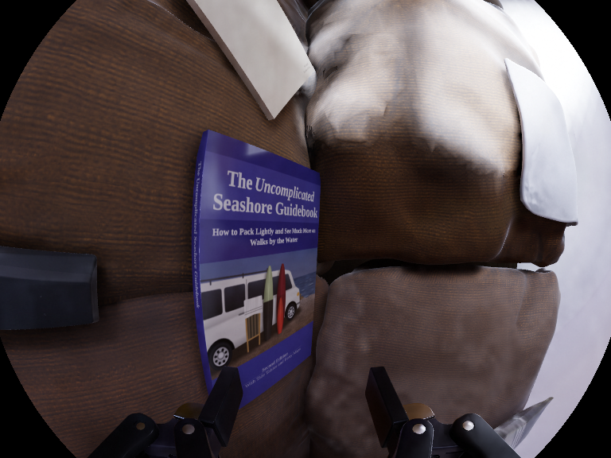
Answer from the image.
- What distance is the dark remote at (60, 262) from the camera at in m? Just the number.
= 0.059
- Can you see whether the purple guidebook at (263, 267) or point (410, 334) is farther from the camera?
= point (410, 334)
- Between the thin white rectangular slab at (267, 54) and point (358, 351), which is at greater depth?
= point (358, 351)
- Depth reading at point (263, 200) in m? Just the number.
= 0.174
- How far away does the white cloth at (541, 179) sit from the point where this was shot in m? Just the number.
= 0.145
